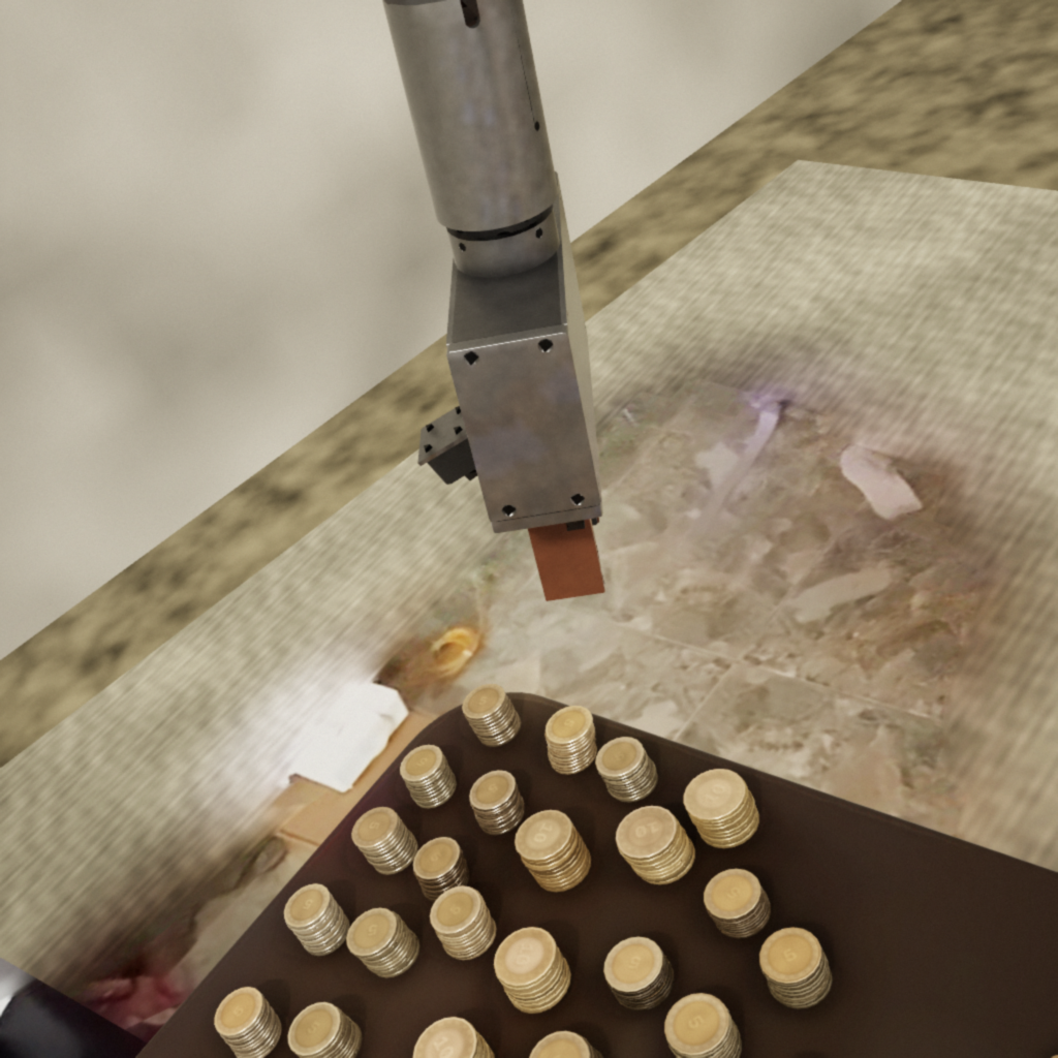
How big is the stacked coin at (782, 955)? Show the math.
Real size ≈ 2.4 cm
Endpoints: (759, 955), (822, 955)
Size in pixels = 822 - 759 = 63 px
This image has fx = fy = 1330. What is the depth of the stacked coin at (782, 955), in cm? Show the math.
Distance from the camera = focal length * real size / size in pixels = 1330 * 2.4 / 63 = 50.7 cm
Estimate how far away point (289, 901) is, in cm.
62.3
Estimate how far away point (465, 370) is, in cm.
47.4
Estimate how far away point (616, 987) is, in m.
0.529
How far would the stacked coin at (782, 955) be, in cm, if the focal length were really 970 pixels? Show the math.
Distance from the camera = focal length * real size / size in pixels = 970 * 2.4 / 63 = 37.0 cm
